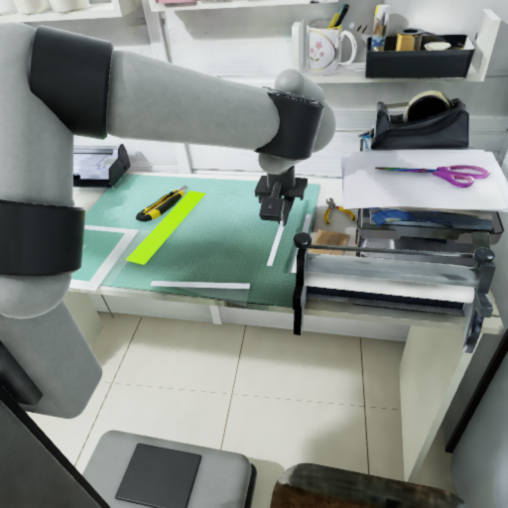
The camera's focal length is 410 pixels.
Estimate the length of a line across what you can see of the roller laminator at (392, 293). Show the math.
Physical size: about 30.9 cm
Edges: (295, 285), (490, 301)
Size in pixels = sqrt((490 - 295)^2 + (301 - 285)^2) = 196 px
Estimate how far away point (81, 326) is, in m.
1.638
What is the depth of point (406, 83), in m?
0.992
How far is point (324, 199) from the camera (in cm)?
104.9
